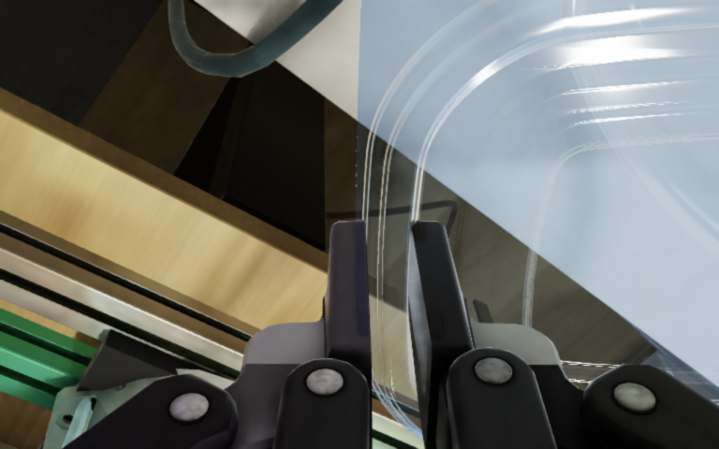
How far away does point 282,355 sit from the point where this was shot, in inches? 4.4 in
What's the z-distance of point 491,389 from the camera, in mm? 100 mm
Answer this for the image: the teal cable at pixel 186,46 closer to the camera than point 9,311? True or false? True
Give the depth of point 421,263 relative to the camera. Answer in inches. 5.0 in
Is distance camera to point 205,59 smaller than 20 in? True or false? True
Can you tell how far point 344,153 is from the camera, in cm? 128.7 cm
